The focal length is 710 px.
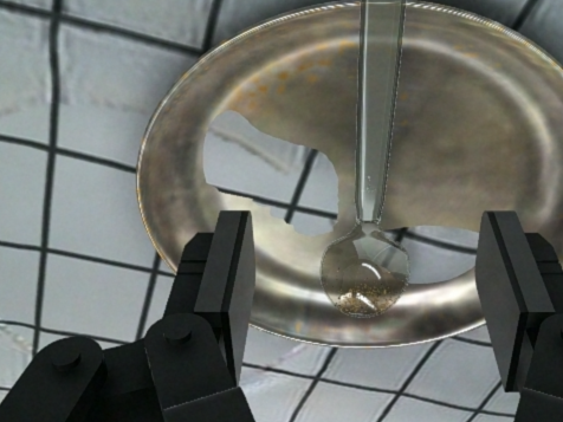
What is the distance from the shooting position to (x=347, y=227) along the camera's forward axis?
0.777 feet

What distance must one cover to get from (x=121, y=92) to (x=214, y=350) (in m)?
0.102

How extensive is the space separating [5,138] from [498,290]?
150 millimetres

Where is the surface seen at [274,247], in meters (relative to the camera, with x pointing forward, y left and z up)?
(0.245, 0.002, -0.013)

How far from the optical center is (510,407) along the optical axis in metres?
0.312

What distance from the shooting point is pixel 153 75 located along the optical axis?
7.81 inches

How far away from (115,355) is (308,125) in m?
0.098

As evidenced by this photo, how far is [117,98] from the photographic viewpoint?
0.672 feet

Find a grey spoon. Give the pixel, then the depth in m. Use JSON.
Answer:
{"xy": [355, 271], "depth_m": 0.251}

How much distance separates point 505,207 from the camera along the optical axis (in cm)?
22.7

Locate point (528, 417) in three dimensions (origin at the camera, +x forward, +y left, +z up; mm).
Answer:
(104, -37, -31)

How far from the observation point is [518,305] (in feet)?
0.435

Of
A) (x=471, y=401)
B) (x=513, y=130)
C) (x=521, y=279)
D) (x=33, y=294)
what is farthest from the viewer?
(x=471, y=401)

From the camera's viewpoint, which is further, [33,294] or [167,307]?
[33,294]

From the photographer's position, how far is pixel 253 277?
17.3 centimetres

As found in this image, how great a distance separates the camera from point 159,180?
0.216 m

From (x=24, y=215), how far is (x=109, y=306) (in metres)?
0.052

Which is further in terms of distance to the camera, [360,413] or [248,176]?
[360,413]
